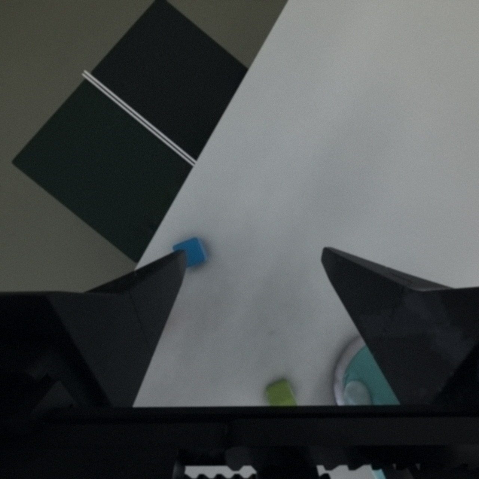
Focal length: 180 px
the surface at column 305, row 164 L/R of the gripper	Right.
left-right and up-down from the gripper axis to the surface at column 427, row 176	Right by 8.5 inches, then up by 1.5 inches.
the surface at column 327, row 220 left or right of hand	Right.
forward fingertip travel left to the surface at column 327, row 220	3.8 inches.
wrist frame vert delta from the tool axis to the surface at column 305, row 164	Up by 2.0 inches.
